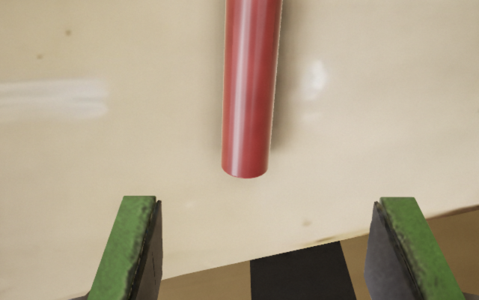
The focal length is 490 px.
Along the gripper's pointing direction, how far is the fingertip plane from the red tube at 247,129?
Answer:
6 centimetres.
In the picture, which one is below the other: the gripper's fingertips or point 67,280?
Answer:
Point 67,280.
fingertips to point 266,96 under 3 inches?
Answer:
Yep.
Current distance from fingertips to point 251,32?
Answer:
6 centimetres.
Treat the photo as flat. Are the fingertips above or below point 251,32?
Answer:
Below.
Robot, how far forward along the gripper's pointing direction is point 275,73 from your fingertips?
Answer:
6 centimetres.
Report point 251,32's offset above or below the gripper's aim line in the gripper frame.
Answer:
3 centimetres up.
